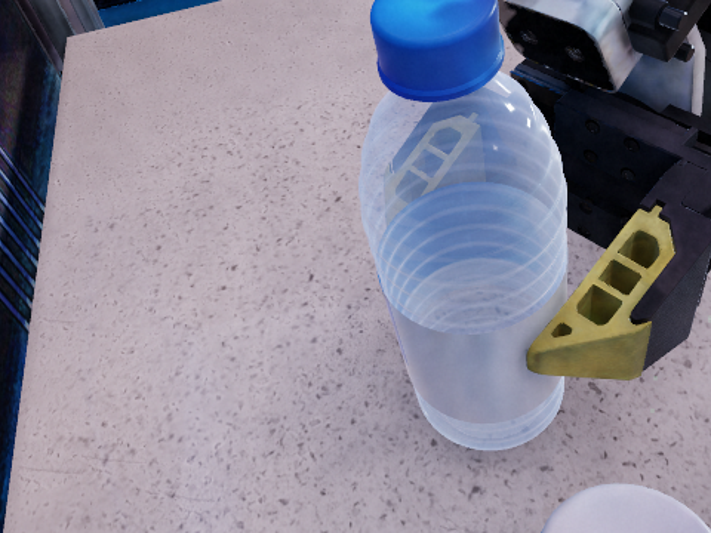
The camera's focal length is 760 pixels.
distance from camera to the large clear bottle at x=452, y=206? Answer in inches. Looks like 7.9 inches.
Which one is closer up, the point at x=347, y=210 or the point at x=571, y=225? Looks like the point at x=571, y=225.
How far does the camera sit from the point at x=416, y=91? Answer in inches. Roughly 7.3 inches.
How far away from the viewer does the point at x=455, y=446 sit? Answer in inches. Around 13.4 inches.
